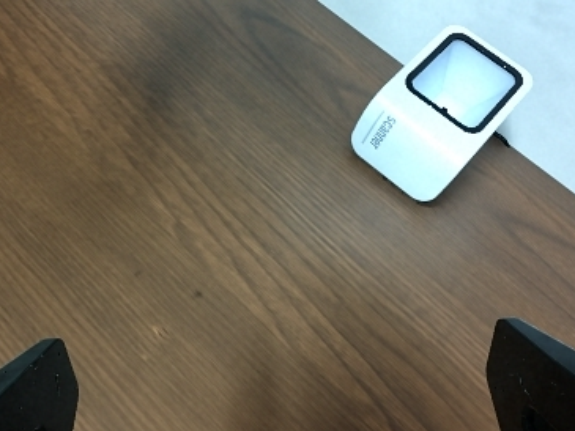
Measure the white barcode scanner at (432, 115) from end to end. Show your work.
Real span: about 14.4 cm
Edge pixels: (382, 174), (492, 47)
Span in pixels = sqrt((492 - 382)^2 + (174 - 47)^2) = 168 px
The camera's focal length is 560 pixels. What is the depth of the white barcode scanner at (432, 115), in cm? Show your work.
Distance = focal length * real span / span in pixels = 560 * 14.4 / 168 = 48.0 cm
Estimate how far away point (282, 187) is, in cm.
42.7
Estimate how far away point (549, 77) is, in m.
0.518
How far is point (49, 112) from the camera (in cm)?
39.9
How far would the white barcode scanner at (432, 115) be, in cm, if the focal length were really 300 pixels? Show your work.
Distance = focal length * real span / span in pixels = 300 * 14.4 / 168 = 25.7 cm
